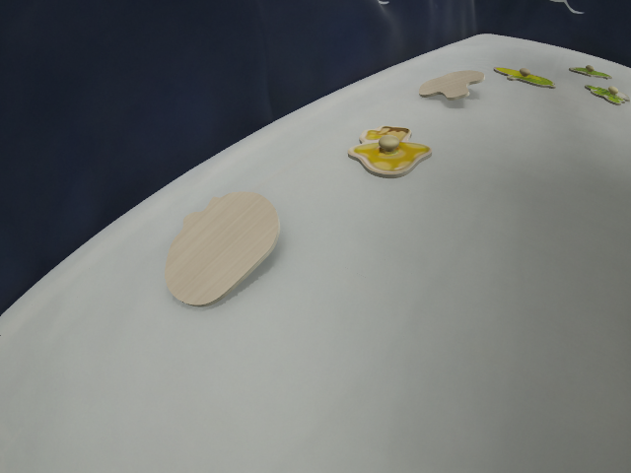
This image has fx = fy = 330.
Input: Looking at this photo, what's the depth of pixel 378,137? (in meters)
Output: 0.209
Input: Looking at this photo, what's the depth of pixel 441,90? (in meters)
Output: 0.250
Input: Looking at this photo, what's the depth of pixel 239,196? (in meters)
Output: 0.152
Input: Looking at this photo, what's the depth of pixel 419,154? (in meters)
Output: 0.185
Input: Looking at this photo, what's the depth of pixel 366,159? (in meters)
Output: 0.190
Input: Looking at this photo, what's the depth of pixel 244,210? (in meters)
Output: 0.146
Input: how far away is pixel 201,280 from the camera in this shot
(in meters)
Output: 0.132
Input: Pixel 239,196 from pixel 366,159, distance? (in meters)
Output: 0.081
